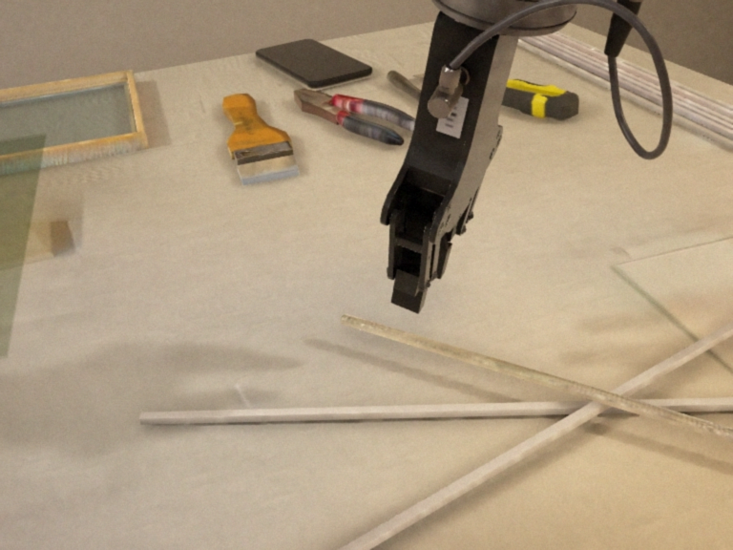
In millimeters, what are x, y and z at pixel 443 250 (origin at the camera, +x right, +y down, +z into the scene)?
(38, -12, 408)

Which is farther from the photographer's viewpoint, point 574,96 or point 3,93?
point 3,93

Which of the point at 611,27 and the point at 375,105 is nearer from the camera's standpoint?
the point at 611,27

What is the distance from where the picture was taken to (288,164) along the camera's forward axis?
27.04 inches

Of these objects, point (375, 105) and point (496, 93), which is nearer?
point (496, 93)

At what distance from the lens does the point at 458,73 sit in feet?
0.946

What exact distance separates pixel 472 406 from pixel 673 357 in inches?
4.23

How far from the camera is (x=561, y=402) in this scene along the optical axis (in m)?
0.405

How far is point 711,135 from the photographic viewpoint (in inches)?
26.59

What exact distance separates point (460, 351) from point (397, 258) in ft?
0.290

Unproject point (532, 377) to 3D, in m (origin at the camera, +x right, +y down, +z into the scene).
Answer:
(0.083, 0.052, 0.410)

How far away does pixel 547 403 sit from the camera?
1.329 ft

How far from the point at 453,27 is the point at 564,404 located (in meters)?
0.197

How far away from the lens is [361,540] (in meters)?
0.338

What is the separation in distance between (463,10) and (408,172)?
0.243 ft

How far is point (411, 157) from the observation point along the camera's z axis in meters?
0.339

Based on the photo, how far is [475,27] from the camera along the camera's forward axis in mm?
292

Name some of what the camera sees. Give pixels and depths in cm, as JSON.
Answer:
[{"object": "thin beige strip", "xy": [703, 428], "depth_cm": 37.1}, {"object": "black phone", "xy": [291, 58], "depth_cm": 94.2}, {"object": "long white strip", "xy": [572, 67], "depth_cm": 85.3}]
